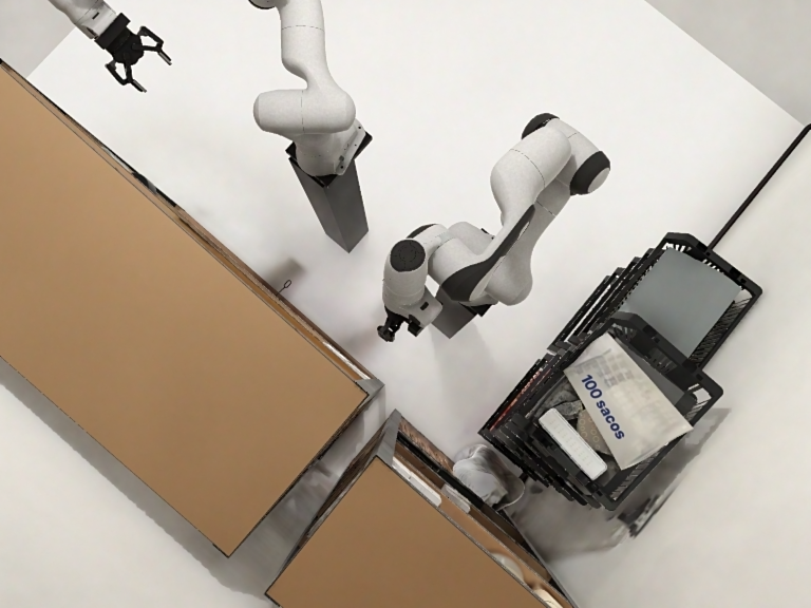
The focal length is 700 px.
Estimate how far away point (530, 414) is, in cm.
186.6
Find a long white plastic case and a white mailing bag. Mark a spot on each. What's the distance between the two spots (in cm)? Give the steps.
Long white plastic case: pixel (571, 445), depth ≈ 176.5 cm
White mailing bag: pixel (604, 367), depth ≈ 182.2 cm
Gap in the image plane ≈ 21.4 cm
Depth gap = 182.2 - 176.5 = 5.7 cm
Total distance = sqrt(gap in the image plane^2 + depth gap^2) = sqrt(21.4^2 + 5.7^2) = 22.1 cm
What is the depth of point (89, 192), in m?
1.330
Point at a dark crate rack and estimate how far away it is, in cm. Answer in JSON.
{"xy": [512, 436], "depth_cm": 214.8}
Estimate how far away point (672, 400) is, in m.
1.792
